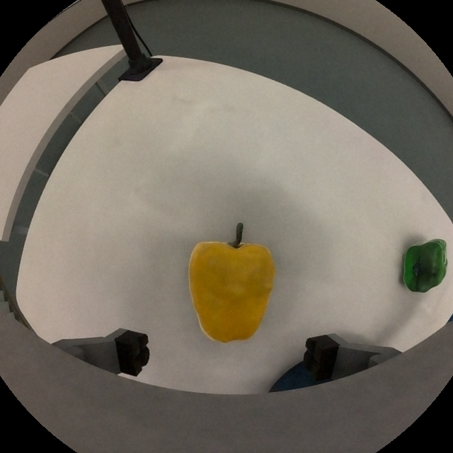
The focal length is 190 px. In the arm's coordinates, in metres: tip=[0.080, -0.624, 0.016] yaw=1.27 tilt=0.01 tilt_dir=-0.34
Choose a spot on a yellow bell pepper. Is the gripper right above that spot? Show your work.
Yellow bell pepper: pixel (238, 278)
Spot straight below the gripper: (227, 315)
Error right in the picture ≈ 0.007 m
Error up in the picture ≈ 0.032 m
Picture right, in the arm's axes = (cos(yaw), sin(yaw)) = (cos(1.27), sin(1.27)) = (0.296, 0.955)
Picture up, in the arm's axes = (-sin(yaw), cos(yaw)) = (-0.955, 0.296)
Move = error right × picture right + error up × picture up = 0.007 × (0.296, 0.955) + 0.032 × (-0.955, 0.296) = (-0.028, 0.016) m
New position = tip + move = (0.080, -0.624) + (-0.028, 0.016) = (0.052, -0.608) m
Distance to move = √((-0.028)² + 0.016²) = 0.032 m
Lined up (within 0.02 m)? 0.032 ≥ 0.02, so no
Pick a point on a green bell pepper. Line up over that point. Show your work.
Green bell pepper: pixel (431, 261)
Spot straight below the gripper: (227, 315)
Error right in the picture ≈ 0.257 m
Error up in the picture ≈ 0.030 m
Picture right, in the arm's axes = (cos(yaw), sin(yaw)) = (cos(1.27), sin(1.27)) = (0.296, 0.955)
Picture up, in the arm's axes = (-sin(yaw), cos(yaw)) = (-0.955, 0.296)
Move = error right × picture right + error up × picture up = 0.257 × (0.296, 0.955) + 0.030 × (-0.955, 0.296) = (0.047, 0.254) m
New position = tip + move = (0.080, -0.624) + (0.047, 0.254) = (0.127, -0.370) m
Distance to move = √(0.047² + 0.254²) = 0.258 m
Lined up before the move (within 0.02 m)? 0.258 ≥ 0.02, so no
